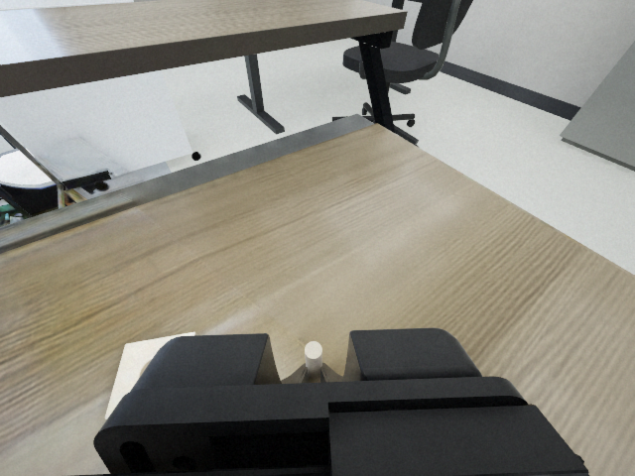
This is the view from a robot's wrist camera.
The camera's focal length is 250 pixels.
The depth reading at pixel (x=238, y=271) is 8.7 in.
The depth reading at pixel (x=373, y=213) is 10.7 in.
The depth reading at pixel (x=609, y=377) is 6.9 in.
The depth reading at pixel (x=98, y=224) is 9.9 in.
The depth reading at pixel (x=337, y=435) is 1.3 in.
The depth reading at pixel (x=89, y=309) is 7.7 in.
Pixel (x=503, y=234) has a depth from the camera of 10.1 in.
